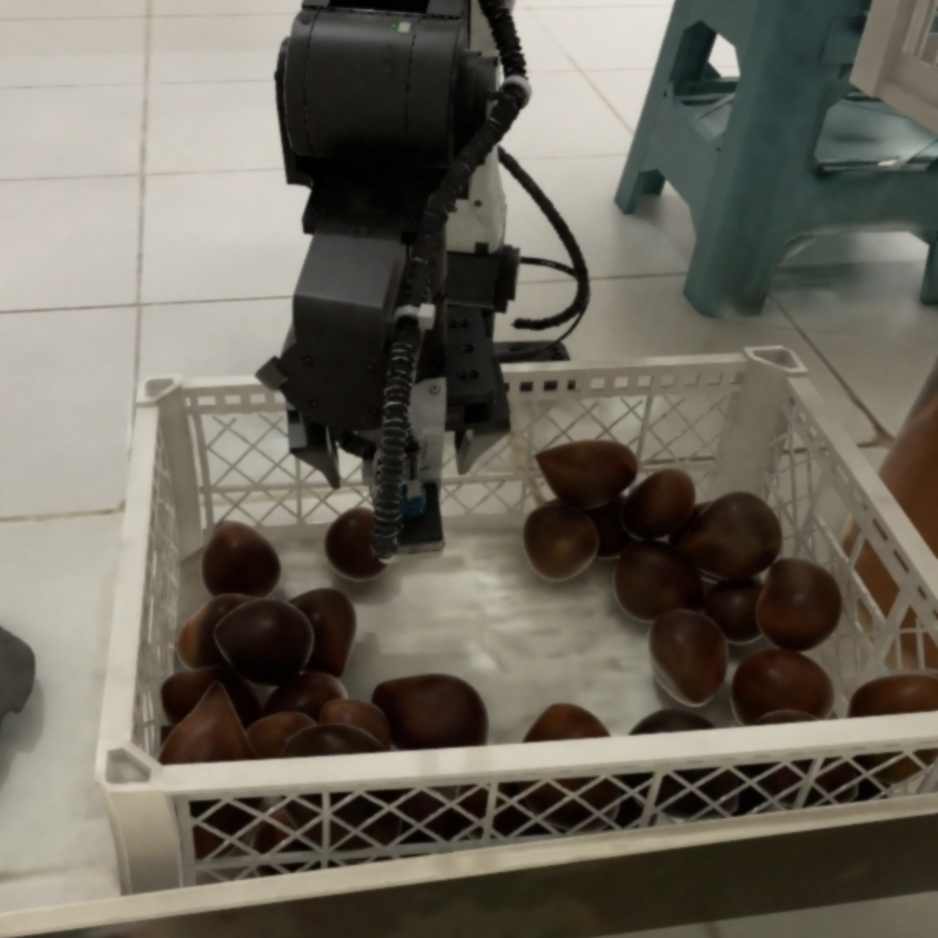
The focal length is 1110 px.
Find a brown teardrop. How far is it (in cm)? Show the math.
Position in the image: (796, 610)
Edge pixels: (760, 594), (840, 616)
Size in pixels = √((840 − 760)² + (616 − 594)²) = 83 px
Actual size ≈ 4.5 cm
Distance = focal length × actual size / size in pixels = 1110 × 4.5 / 83 = 60.2 cm
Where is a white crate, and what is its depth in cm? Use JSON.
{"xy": [495, 648], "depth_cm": 69.7}
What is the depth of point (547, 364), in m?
0.714
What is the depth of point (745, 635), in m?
0.683
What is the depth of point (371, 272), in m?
0.439
